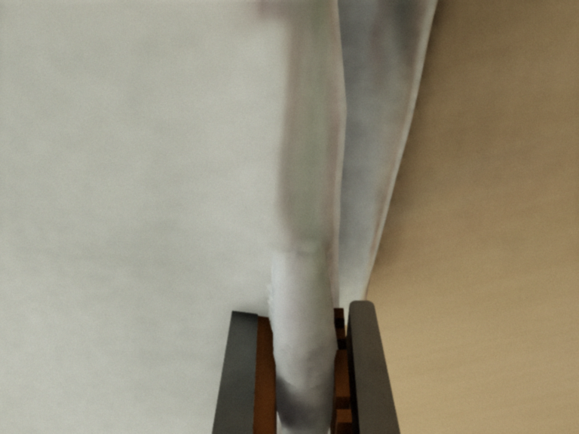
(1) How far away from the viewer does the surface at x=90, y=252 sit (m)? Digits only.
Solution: 0.099
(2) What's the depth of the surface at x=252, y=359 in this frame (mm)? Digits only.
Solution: 99
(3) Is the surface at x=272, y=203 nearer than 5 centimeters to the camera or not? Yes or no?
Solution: no
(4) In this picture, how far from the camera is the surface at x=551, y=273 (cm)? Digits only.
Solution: 21.1
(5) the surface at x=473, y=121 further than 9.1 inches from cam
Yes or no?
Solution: no
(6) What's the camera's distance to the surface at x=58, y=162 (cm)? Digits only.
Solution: 8.7
